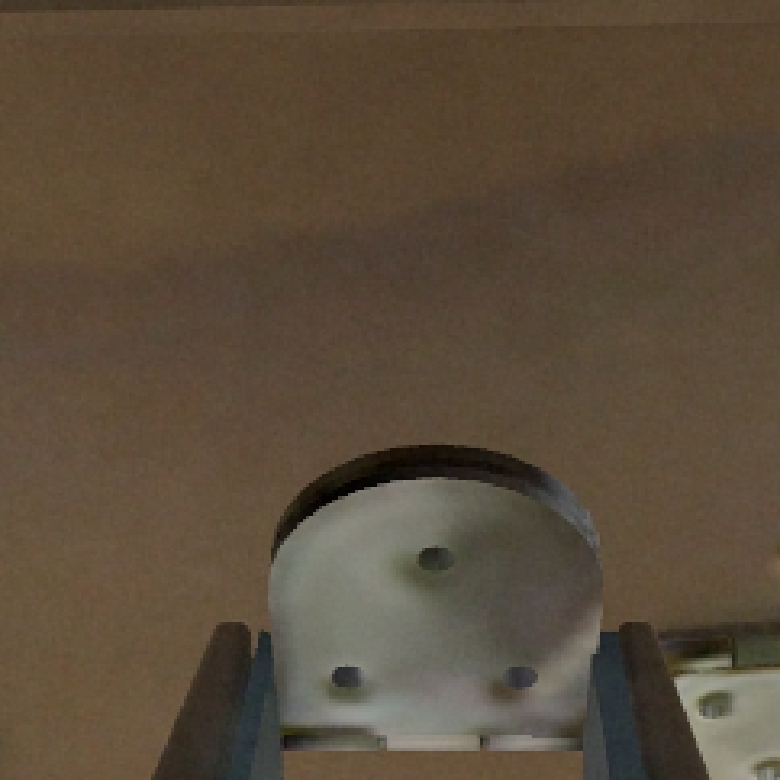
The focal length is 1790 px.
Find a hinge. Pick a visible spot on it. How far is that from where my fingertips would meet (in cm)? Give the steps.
Where the fingertips would meet: at (434, 719), depth ≈ 18.9 cm
Hinge: at (491, 643), depth ≈ 17.8 cm
Forward = object depth - fingertip depth = 17.8 - 18.9 = -1.1 cm
Right of the fingertips ≈ 0.6 cm
Down from the fingertips ≈ -0.9 cm
Straight-line distance = sqrt(forward^2 + right^2 + down^2) = sqrt((-1.1)^2 + 0.6^2 + (-0.9)^2) = 1.5 cm
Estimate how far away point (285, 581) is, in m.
0.171
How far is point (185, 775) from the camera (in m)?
0.156
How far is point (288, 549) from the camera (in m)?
0.168
